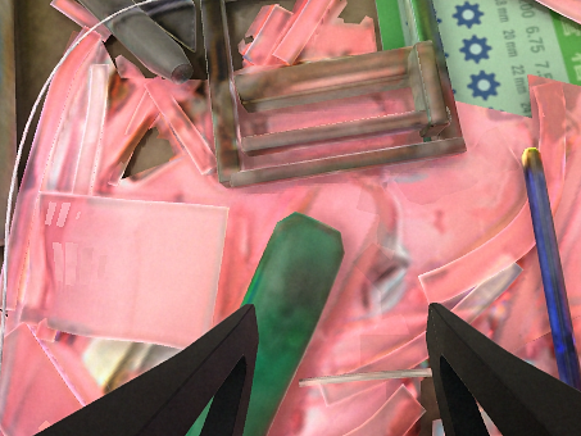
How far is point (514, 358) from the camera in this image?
6.6cm

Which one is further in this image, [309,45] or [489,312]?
[309,45]

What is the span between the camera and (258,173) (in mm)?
174

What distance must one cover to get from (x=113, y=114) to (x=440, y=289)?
19.1cm

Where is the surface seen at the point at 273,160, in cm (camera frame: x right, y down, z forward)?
(-0.8, -3.0, 18.7)

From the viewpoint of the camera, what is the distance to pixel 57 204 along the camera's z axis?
190mm

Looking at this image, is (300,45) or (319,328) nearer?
(319,328)

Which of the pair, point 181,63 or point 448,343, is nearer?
point 448,343

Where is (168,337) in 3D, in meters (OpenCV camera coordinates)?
(-0.053, 0.053, 0.167)

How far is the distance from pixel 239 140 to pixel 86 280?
3.82 inches

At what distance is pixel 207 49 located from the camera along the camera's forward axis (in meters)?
0.191

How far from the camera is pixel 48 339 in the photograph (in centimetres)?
18.4

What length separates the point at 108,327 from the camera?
17.3 centimetres

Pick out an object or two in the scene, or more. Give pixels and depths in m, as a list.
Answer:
- blue pen [571,378]: 0.140 m

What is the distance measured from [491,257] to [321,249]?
0.263 feet

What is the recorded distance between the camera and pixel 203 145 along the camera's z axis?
19.1cm

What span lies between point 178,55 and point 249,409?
168 millimetres

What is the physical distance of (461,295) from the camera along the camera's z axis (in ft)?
0.533
